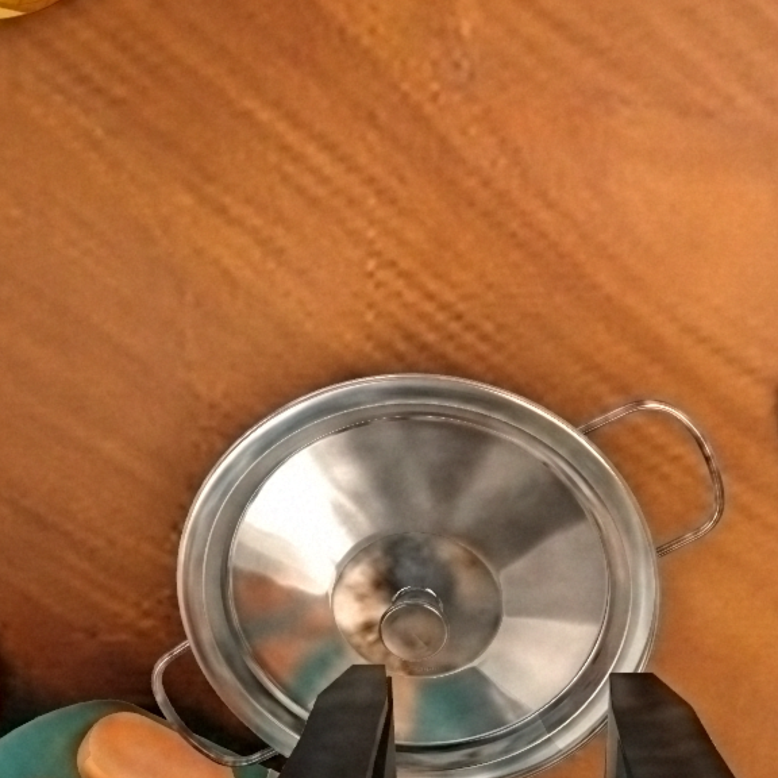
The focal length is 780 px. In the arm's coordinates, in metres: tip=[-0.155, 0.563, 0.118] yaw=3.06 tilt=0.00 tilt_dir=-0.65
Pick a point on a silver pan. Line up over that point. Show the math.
Silver pan: at (654, 404)
Where the gripper would land: (496, 624)
Error right in the image ≈ 0.031 m
Error up in the image ≈ 0.046 m
Image right, in the arm's axes = (cos(yaw), sin(yaw)) = (cos(3.06), sin(3.06)) = (-0.997, 0.082)
Image up, in the arm's axes = (-sin(yaw), cos(yaw)) = (-0.082, -0.997)
Move = error right × image right + error up × image up = 0.031 × (-0.997, 0.082) + 0.046 × (-0.082, -0.997) = (-0.035, -0.043) m
Goal = tip + move = (-0.155, 0.563) + (-0.035, -0.043) = (-0.190, 0.520) m
Length of the move = √((-0.035)² + (-0.043)²) = 0.055 m
Already lined up (within 0.02 m)? 0.055 ≥ 0.02, so no
